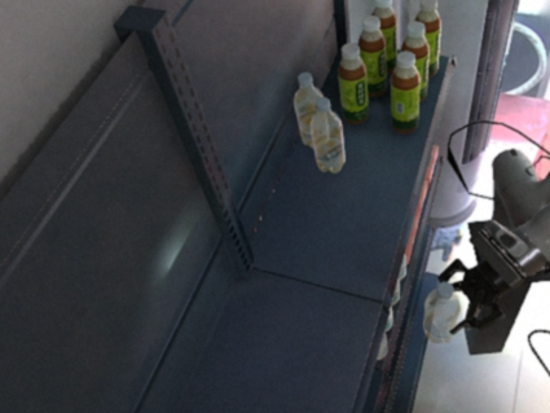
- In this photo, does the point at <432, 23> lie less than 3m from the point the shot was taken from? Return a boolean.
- true
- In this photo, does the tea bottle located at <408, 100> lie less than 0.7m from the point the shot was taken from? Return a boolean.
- false
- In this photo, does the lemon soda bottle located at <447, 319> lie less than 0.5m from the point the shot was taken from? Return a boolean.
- false
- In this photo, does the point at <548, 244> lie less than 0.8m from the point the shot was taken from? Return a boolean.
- false
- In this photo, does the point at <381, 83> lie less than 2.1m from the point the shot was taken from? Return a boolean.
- true
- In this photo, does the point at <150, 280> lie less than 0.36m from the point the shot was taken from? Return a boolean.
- false
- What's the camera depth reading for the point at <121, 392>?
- 0.89m
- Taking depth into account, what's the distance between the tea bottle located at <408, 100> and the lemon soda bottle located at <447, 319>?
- 0.47m
